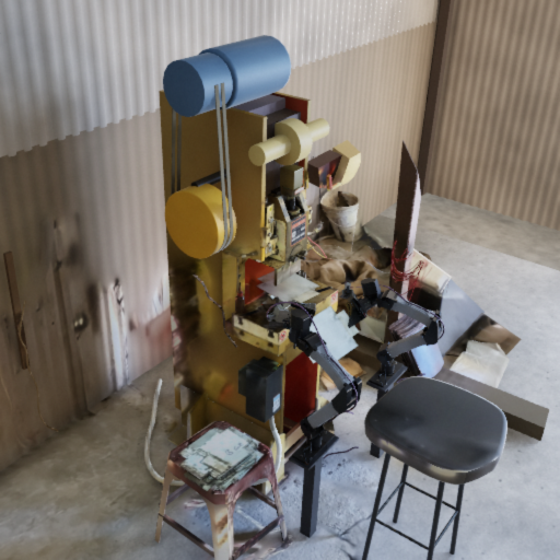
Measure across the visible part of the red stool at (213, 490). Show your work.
Physical span ≈ 47.9 cm
Edge pixels: (161, 490), (278, 490)
Span in the image = 278 − 161 = 117 px
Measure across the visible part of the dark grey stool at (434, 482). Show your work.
Physical span ≈ 66.6 cm
Edge pixels: (433, 552), (436, 379)
Span in the image = √((436 − 433)² + (552 − 379)²) = 173 px
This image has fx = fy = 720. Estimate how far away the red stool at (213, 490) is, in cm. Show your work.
Depth = focal length × physical span / span in the image = 720 × 47.9 / 117 = 294.8 cm
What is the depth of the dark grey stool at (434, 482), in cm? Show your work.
Depth = focal length × physical span / span in the image = 720 × 66.6 / 173 = 277.2 cm
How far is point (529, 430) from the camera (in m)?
3.740
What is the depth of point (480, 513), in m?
3.307
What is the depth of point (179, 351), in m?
3.512
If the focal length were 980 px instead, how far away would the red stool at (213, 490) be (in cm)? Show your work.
Depth = focal length × physical span / span in the image = 980 × 47.9 / 117 = 401.2 cm
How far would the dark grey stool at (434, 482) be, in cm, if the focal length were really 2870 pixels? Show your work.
Depth = focal length × physical span / span in the image = 2870 × 66.6 / 173 = 1104.9 cm
